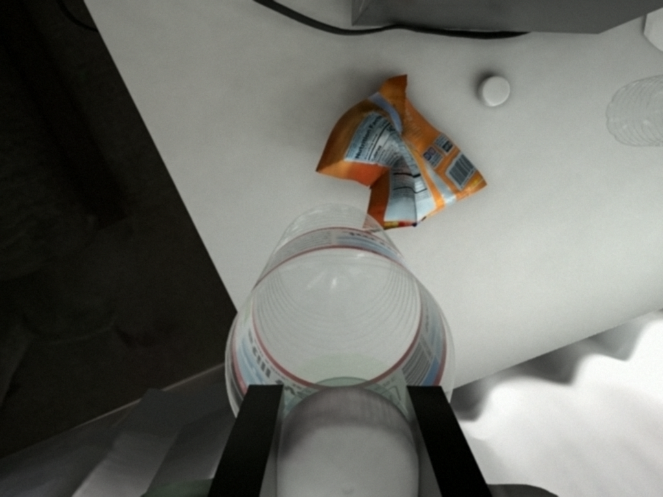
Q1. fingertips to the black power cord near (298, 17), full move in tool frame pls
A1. 30 millimeters to the left; 167 millimeters up; 346 millimeters forward

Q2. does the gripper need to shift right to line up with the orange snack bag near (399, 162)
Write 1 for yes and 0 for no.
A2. 1

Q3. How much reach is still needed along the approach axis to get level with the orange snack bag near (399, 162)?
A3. 346 millimeters

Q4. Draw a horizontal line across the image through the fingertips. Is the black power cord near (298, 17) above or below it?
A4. above

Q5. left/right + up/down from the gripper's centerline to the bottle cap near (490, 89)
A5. 148 millimeters to the right; 113 millimeters up

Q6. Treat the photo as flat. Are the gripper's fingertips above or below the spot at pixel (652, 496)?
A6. above

